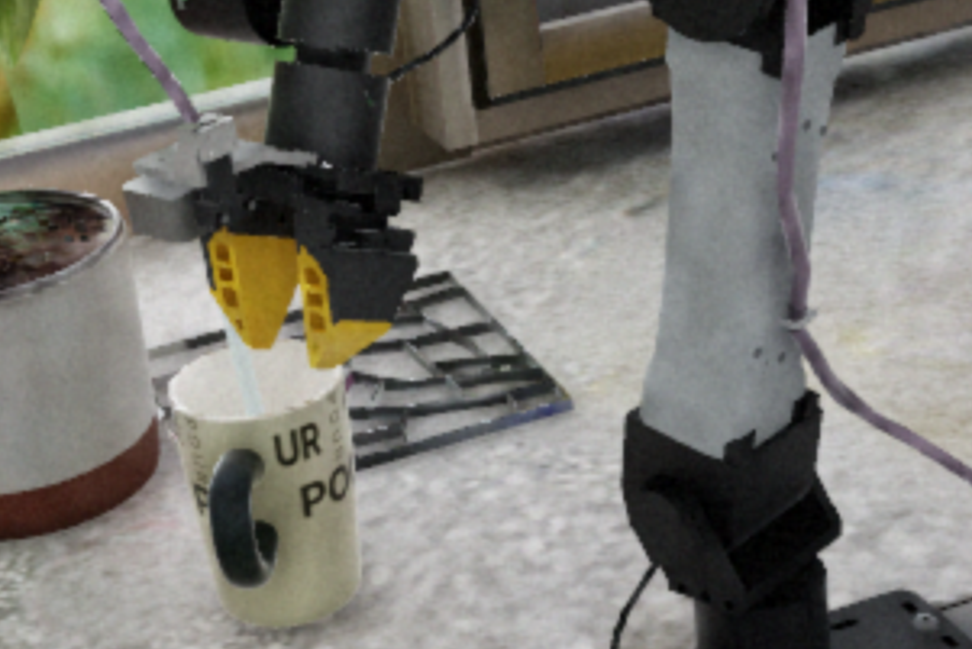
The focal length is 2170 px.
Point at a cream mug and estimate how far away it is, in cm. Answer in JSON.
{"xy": [269, 550], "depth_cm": 109.4}
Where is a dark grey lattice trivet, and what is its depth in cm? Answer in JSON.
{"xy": [405, 450], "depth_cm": 128.8}
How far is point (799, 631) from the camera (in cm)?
98.6
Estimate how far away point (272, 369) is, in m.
1.158
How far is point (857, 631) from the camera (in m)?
1.055
